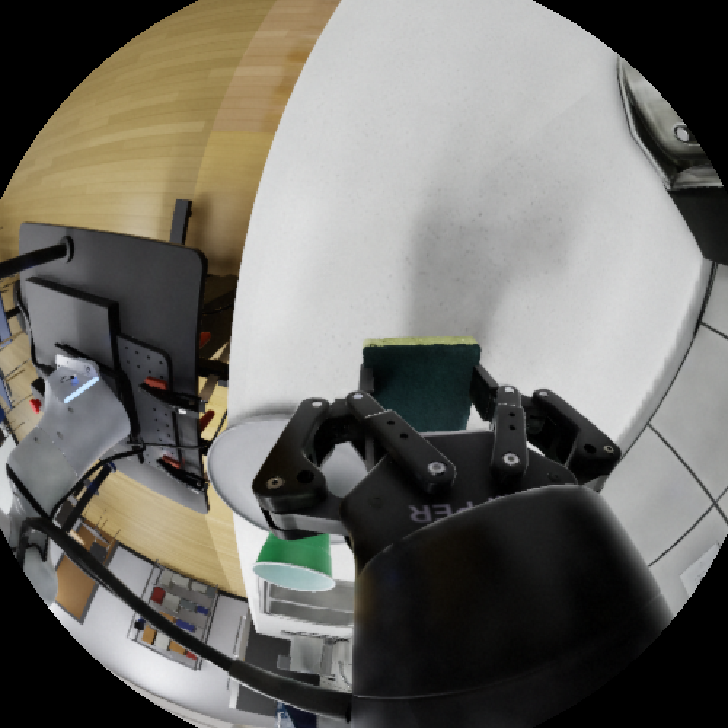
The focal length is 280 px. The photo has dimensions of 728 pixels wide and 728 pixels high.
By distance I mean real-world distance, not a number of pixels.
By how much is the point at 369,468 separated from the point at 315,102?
25.1 cm

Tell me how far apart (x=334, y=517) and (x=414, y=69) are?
0.288 metres

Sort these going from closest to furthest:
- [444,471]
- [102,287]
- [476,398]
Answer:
[444,471], [476,398], [102,287]

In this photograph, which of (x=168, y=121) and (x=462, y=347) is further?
(x=168, y=121)

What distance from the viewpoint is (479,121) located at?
0.475 ft

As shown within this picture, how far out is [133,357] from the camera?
12.65 inches

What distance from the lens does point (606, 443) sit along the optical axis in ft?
0.256

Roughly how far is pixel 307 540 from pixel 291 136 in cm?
36.6

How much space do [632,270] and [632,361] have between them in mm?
125

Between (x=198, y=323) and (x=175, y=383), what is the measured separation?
0.116 m

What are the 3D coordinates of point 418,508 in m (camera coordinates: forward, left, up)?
(0.070, -0.016, -0.041)

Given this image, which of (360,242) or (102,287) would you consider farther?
(102,287)

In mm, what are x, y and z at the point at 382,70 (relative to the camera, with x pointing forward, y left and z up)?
(127, -14, 229)

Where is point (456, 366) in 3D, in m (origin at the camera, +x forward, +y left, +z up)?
(0.157, -0.055, -0.001)

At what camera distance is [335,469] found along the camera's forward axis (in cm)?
30.2

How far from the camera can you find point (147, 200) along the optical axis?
827 millimetres

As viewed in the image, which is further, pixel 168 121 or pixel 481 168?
pixel 168 121

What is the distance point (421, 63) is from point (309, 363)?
0.937 ft

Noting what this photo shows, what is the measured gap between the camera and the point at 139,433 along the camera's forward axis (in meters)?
0.387

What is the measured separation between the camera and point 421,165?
167 millimetres

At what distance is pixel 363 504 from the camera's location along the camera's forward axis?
0.073 meters

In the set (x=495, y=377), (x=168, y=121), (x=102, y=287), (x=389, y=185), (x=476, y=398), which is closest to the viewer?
(x=476, y=398)

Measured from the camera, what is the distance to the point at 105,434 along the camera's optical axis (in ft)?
0.949
